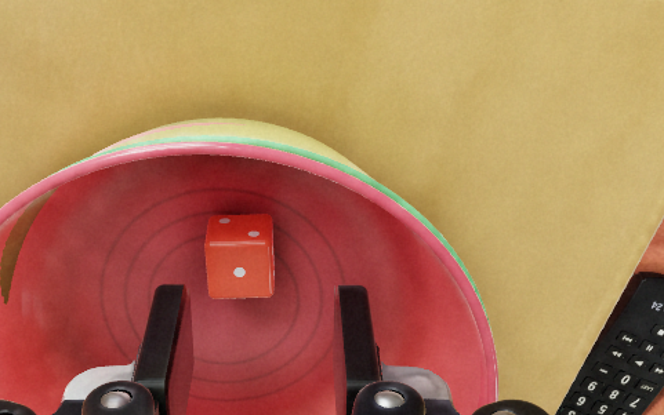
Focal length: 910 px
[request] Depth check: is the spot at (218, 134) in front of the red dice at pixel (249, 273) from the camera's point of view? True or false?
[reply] True.
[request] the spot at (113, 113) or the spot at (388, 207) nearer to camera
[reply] The spot at (388, 207).
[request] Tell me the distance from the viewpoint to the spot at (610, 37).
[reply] 20.9 cm.
